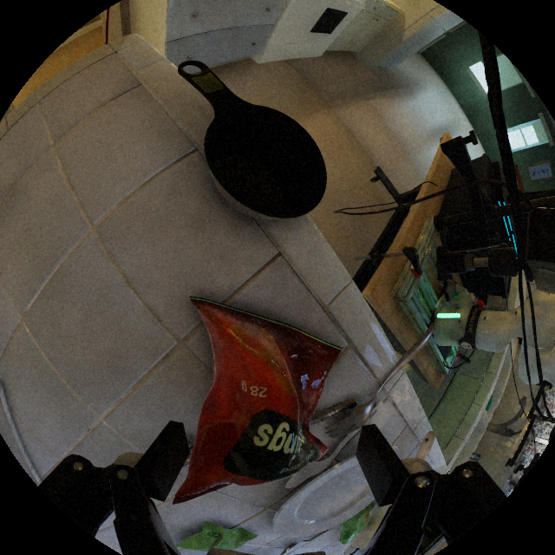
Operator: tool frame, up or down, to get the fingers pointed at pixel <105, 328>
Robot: To aim directly at pixel <105, 328>, the end effector must shift, in its own frame, up.
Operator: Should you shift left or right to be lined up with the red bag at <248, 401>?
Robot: I'm going with left.
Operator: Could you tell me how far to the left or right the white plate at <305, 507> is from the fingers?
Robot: Something like 4.0 cm to the right.
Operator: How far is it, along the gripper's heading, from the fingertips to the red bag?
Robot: Close to 0.5 cm.
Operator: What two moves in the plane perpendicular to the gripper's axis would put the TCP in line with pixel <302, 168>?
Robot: It needs 2.3 cm to the right and 16.9 cm up.
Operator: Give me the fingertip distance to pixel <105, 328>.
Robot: 13.5 cm from the fingertips.
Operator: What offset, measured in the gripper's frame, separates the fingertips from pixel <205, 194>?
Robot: It needs 5.2 cm to the left, 14.3 cm up and 5.6 cm forward.
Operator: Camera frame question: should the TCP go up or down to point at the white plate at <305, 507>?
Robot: Move the hand down.
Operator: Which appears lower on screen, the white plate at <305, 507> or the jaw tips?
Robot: The white plate at <305, 507> is lower in the image.
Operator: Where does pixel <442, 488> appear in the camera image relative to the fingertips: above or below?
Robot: Pixel <442, 488> appears below the fingertips in the camera image.
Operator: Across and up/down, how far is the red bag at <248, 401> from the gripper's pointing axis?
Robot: Aligning the claw with the red bag at <248, 401> in the tool frame takes 1.3 cm to the left and 1.6 cm up.
